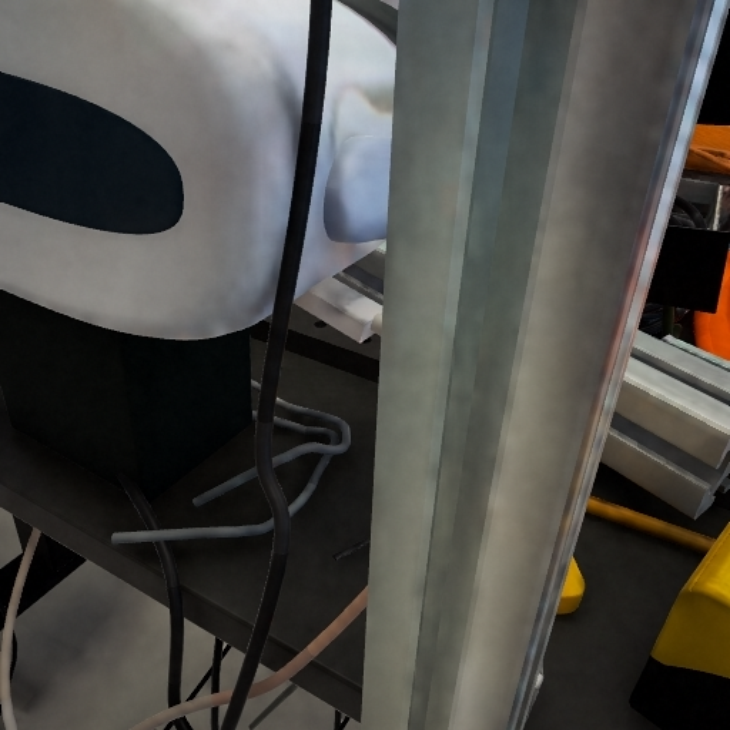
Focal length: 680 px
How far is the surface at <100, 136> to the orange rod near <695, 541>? roughly 22.7 centimetres
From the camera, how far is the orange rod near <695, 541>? roughly 24.0 centimetres
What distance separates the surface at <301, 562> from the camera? roughly 22.8 centimetres
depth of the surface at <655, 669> roughly 18.1 centimetres
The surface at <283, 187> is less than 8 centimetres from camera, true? no
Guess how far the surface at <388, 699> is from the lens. roughly 12.9 centimetres
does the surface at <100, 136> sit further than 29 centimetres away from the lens no
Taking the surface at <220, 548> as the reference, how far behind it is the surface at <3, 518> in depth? roughly 90.6 centimetres
